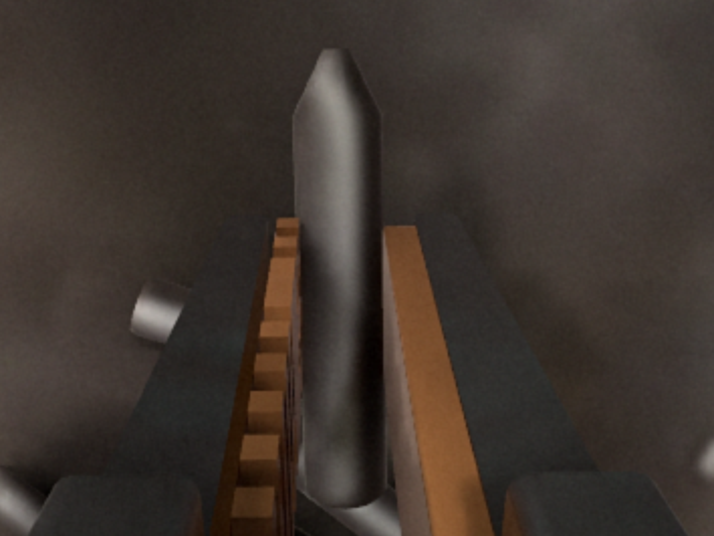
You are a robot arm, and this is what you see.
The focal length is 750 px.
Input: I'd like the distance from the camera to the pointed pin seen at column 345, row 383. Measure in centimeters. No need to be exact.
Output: Roughly 7 cm from the viewpoint.
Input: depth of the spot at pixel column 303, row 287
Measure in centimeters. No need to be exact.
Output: 7 cm or so.
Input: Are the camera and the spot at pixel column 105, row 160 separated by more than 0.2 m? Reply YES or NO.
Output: NO.
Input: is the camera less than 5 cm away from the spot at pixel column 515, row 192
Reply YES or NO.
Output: NO.
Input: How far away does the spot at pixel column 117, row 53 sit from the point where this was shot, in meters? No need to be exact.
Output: It's roughly 0.10 m from the lens.
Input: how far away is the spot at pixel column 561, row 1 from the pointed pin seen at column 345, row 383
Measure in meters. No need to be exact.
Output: approx 0.06 m
